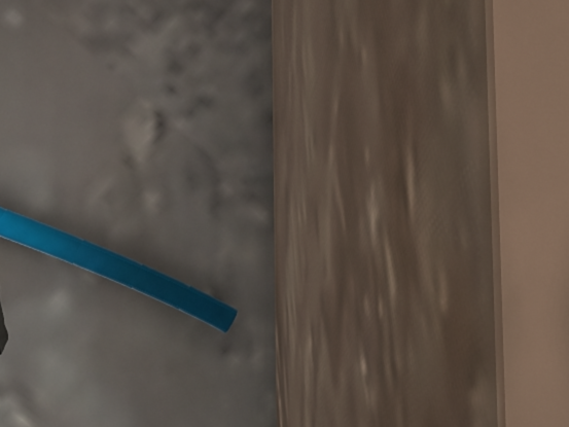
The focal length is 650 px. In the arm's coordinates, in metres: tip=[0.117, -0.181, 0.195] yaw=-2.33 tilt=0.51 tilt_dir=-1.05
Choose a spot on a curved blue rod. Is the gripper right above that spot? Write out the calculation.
Curved blue rod: pixel (198, 300)
Spot straight below the gripper: (215, 255)
Gap right in the picture ~ -0.007 m
Gap up in the picture ~ -0.016 m
Picture right, in the arm's axes = (cos(yaw), sin(yaw)) = (cos(-2.33), sin(-2.33)) = (-0.688, -0.725)
Picture up, in the arm's axes = (-sin(yaw), cos(yaw)) = (0.725, -0.688)
Move = gap right * picture right + gap up * picture up = -0.007 * (-0.688, -0.725) + (-0.016) * (0.725, -0.688) = (-0.007, 0.016) m
Target = tip + move = (0.117, -0.181) + (-0.007, 0.016) = (0.110, -0.165) m
Distance to move = sqrt((-0.007)**2 + 0.016**2) = 0.017 m
Lined up (within 0.02 m)? 0.017 < 0.02, so yes
